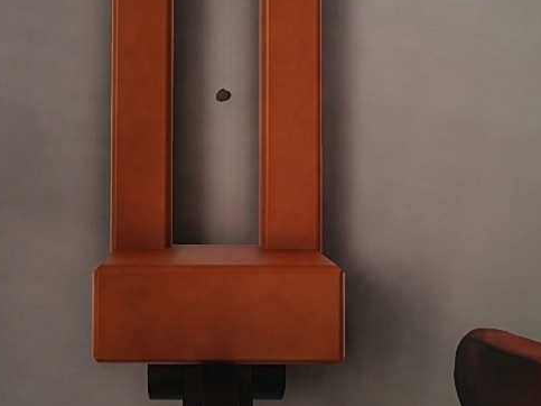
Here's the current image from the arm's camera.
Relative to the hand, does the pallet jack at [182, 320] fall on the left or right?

left

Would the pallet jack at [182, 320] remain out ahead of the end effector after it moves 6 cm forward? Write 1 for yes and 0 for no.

0

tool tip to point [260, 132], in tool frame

right by 0.9 cm; up by 3.2 cm; forward by 6.6 cm

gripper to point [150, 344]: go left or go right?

left

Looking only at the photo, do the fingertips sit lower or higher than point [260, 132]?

lower

